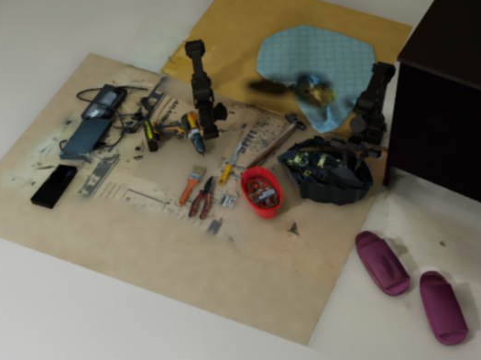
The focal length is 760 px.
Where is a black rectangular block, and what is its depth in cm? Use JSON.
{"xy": [55, 179], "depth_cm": 323.9}
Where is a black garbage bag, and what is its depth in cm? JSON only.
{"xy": [291, 168], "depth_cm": 304.5}
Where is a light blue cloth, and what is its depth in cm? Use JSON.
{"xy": [344, 70], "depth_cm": 346.3}
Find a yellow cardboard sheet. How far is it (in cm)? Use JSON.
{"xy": [252, 5], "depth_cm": 384.2}
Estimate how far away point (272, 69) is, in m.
3.527
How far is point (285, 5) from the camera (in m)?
3.812
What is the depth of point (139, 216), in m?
3.105
